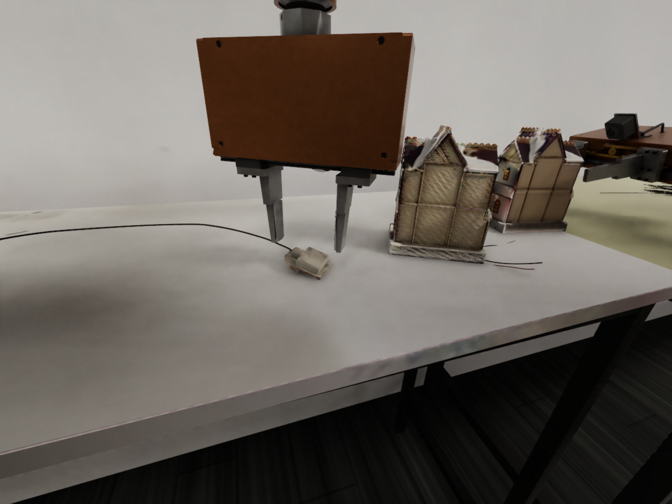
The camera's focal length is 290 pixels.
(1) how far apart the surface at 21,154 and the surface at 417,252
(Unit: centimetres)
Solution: Approximately 60.5 cm
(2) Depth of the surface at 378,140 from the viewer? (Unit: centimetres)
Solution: Approximately 20.6 cm
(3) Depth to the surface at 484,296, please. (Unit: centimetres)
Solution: Approximately 24.9 cm
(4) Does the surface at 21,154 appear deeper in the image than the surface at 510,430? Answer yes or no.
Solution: No
